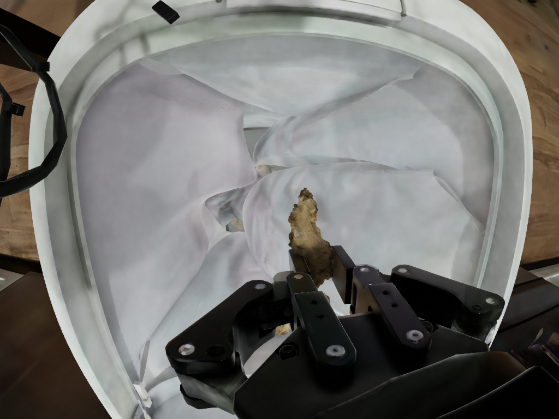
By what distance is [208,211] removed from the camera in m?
0.480

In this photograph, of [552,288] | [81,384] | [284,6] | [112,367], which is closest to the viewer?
[284,6]

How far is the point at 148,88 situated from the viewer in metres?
0.164

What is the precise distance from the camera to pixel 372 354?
0.072m

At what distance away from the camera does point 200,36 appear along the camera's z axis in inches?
4.20

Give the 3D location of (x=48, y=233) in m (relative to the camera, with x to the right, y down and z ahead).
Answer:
(-0.119, 0.012, 0.103)

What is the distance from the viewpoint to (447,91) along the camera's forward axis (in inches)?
6.36

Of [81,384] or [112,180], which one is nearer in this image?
[112,180]

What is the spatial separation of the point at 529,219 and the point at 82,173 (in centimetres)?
133.6

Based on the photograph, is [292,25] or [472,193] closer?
[292,25]

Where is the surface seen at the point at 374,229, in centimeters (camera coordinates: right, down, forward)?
(8.9, 1.9, 24.2)

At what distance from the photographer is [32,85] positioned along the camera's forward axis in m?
0.561

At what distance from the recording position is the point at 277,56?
0.174 meters

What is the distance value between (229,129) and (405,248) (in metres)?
0.267

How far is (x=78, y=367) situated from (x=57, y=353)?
0.229 ft

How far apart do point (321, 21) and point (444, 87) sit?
11.4 cm

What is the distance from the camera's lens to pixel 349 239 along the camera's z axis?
0.854ft
